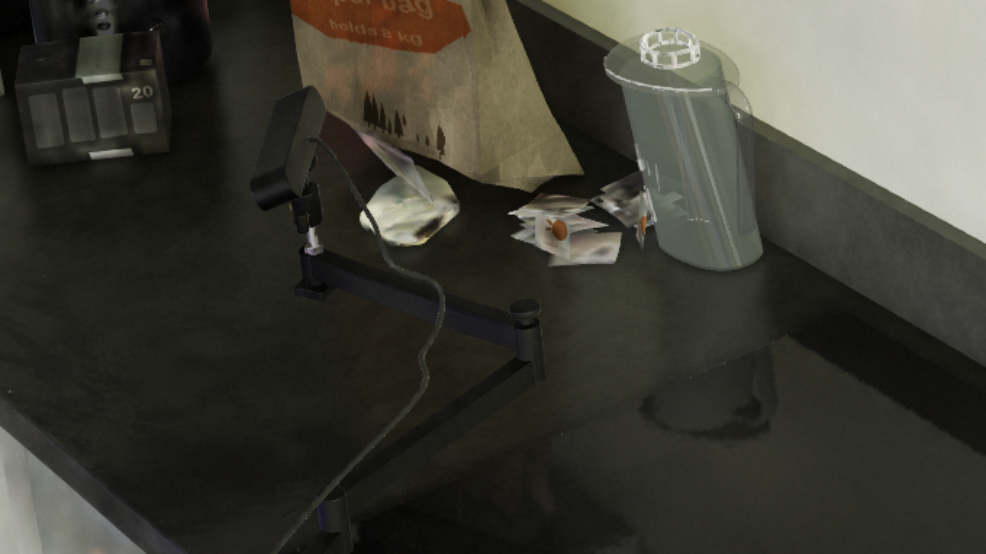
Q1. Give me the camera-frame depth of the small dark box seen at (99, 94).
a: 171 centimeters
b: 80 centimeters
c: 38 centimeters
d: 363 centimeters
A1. d

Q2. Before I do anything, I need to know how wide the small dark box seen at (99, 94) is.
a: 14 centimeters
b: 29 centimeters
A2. a

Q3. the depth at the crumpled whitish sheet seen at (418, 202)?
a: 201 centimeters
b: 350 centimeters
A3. b

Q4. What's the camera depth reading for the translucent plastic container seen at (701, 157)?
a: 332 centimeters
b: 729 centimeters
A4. a

